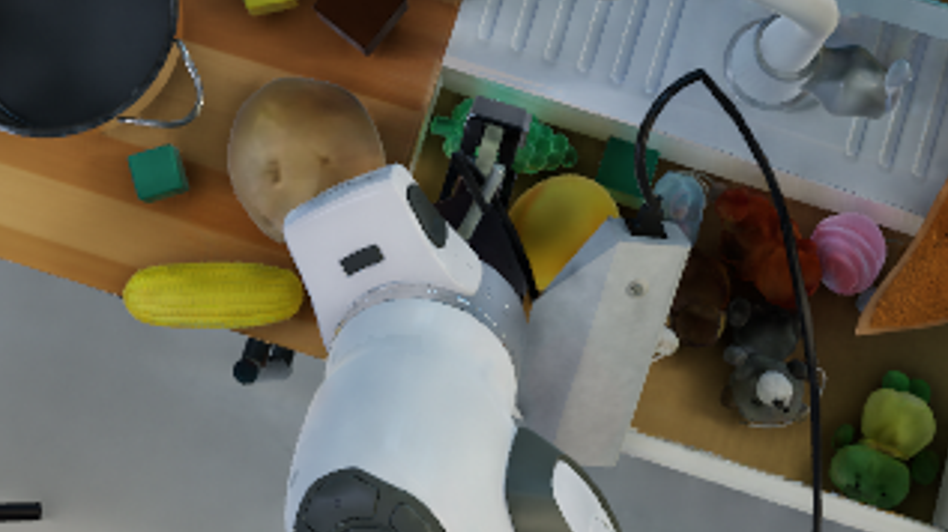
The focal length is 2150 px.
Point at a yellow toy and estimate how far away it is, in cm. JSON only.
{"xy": [249, 282], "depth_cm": 108.1}
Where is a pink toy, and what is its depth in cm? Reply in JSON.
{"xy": [844, 249], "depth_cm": 116.6}
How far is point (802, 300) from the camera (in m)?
1.04
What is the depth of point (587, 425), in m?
1.04
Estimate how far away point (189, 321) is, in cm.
108.2
